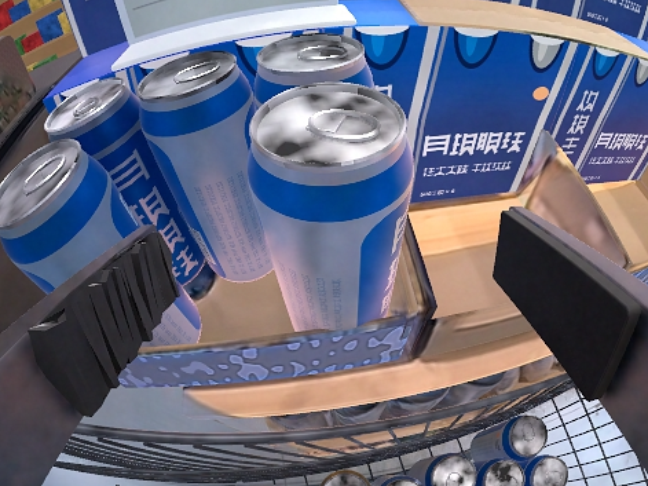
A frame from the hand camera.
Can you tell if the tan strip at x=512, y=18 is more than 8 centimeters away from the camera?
yes

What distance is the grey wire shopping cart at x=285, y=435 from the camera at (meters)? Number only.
0.189

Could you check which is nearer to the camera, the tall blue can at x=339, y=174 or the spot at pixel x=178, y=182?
tall blue can at x=339, y=174

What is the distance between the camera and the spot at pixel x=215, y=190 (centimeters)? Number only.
18.3

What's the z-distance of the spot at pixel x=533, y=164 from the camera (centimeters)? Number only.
27.4

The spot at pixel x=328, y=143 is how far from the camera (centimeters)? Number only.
11.1

